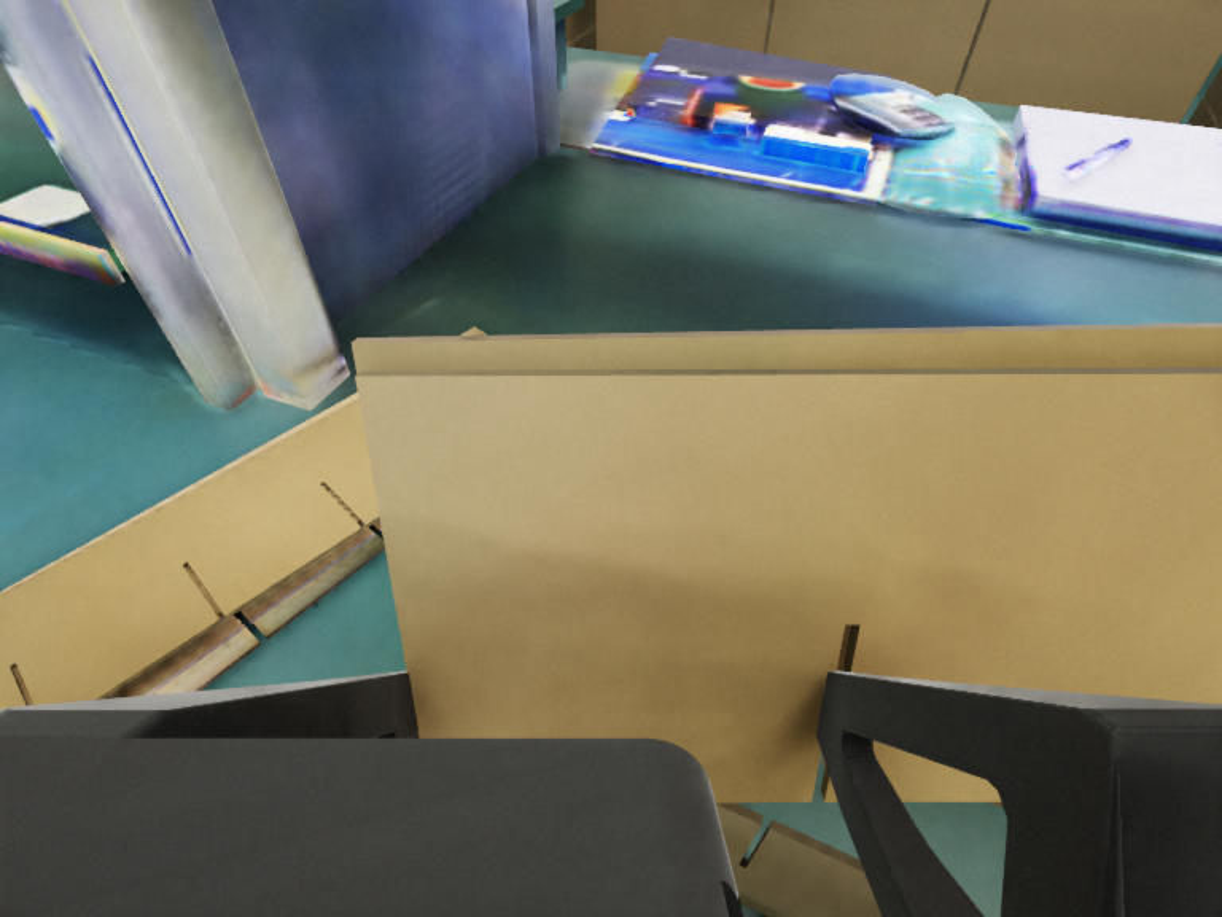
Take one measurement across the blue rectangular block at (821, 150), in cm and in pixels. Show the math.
Physical span ~ 12.1 cm
Endpoints: (762, 139), (866, 159)
Span in the image = sqrt((866 - 762)**2 + (159 - 139)**2) = 106 px
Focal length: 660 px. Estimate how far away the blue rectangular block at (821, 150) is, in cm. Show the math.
Distance = focal length * physical span / span in the image = 660 * 12.1 / 106 = 75.3 cm
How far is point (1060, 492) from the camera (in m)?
0.112
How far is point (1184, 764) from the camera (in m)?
0.060
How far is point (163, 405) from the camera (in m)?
0.495
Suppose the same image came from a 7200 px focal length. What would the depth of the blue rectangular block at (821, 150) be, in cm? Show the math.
Distance = focal length * physical span / span in the image = 7200 * 12.1 / 106 = 821.9 cm
